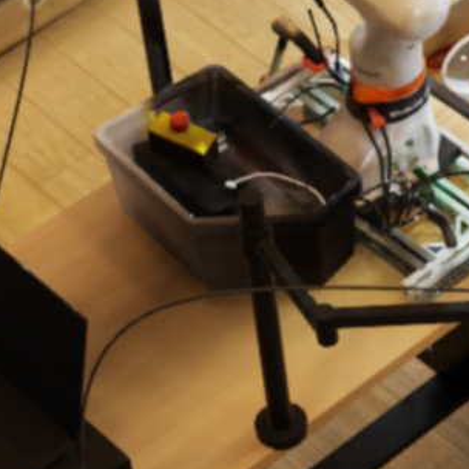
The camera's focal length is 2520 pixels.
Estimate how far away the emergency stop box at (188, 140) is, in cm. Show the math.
True size: about 11.1 cm
Edges: (151, 124), (218, 154)
Size in pixels = sqrt((218 - 151)^2 + (154 - 124)^2) = 73 px
Distance = focal length * true size / size in pixels = 2520 * 11.1 / 73 = 383.2 cm
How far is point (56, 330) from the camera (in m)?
3.396
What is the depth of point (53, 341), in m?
3.411
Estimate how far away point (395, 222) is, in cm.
374.7
